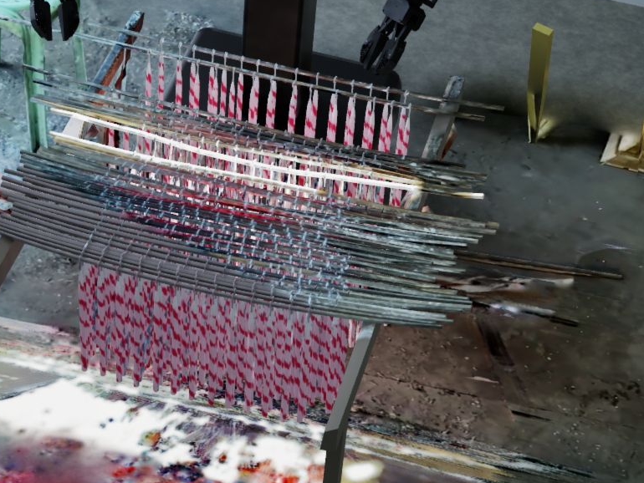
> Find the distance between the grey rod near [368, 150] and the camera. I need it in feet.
15.0
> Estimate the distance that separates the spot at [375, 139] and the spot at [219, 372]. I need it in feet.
3.5
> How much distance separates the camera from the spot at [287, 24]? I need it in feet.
16.6
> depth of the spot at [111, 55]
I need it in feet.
15.6
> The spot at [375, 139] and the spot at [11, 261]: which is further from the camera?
spot at [375, 139]
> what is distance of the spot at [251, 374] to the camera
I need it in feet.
14.3
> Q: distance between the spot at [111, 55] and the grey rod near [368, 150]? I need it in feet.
2.2
